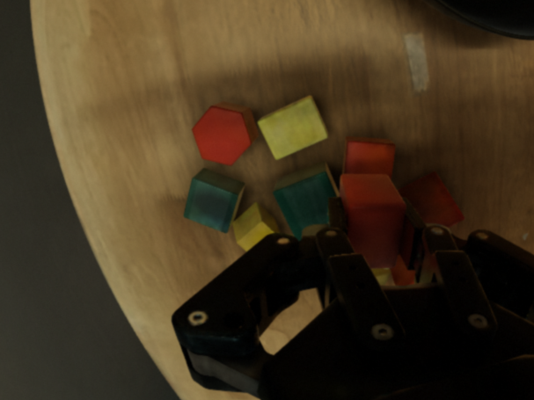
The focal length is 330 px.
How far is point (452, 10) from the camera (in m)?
0.135
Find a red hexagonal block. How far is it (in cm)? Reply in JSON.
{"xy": [230, 120], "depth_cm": 19.2}
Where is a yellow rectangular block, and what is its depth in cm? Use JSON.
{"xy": [303, 117], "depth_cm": 20.0}
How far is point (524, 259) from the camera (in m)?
0.101
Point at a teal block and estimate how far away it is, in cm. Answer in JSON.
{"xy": [214, 189], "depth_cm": 21.0}
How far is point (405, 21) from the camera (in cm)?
19.7
